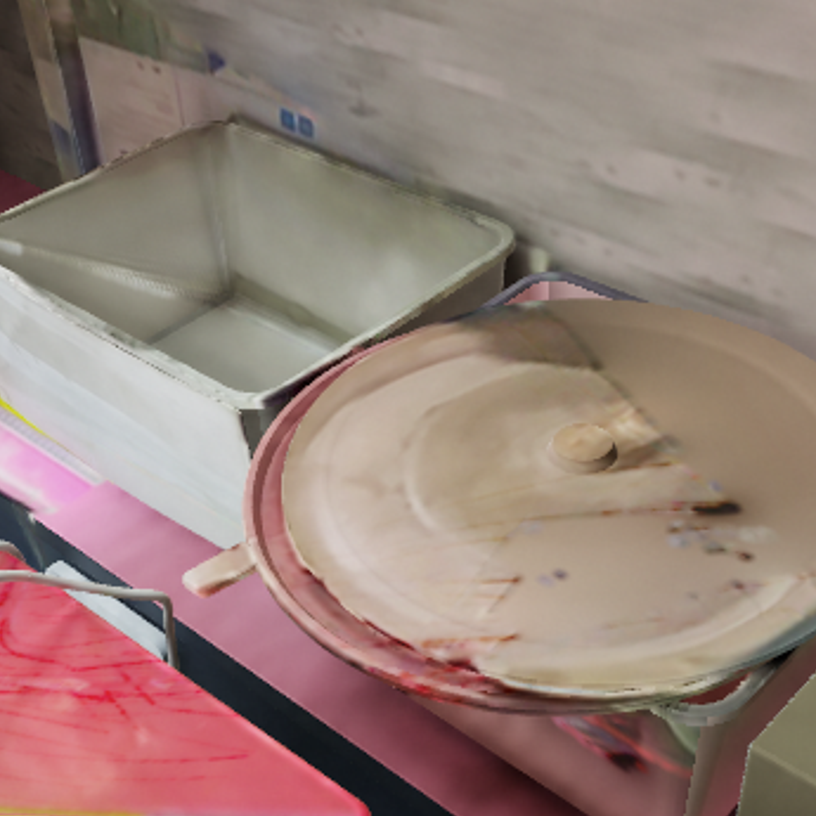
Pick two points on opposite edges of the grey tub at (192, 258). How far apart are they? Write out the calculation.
Actual span ≈ 21.0 cm
Edges: (42, 434), (326, 158)
Span in the image = √((326 − 42)² + (434 − 158)²) = 396 px
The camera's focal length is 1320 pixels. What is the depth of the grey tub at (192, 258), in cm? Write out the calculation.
Distance from the camera = focal length × actual span / span in the image = 1320 × 21.0 / 396 = 70.0 cm
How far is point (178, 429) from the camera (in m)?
0.584
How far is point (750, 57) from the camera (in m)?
0.499
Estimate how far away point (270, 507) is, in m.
0.495
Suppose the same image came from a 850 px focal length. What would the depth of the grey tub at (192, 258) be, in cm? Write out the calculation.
Distance from the camera = focal length × actual span / span in the image = 850 × 21.0 / 396 = 45.1 cm
